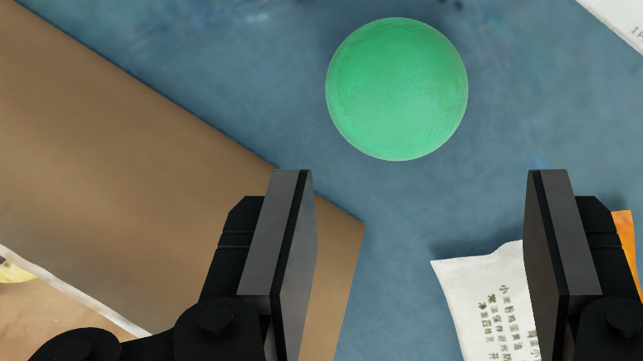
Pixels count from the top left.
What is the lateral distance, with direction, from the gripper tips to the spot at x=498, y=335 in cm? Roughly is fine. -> right by 4
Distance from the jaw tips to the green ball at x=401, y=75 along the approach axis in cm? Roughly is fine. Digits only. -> 18
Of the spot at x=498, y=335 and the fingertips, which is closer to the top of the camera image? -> the fingertips
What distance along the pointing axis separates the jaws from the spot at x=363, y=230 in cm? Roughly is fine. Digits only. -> 21
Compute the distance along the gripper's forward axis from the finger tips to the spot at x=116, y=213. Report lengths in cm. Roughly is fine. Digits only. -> 13
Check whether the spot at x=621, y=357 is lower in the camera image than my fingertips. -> yes
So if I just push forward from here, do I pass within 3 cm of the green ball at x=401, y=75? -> no
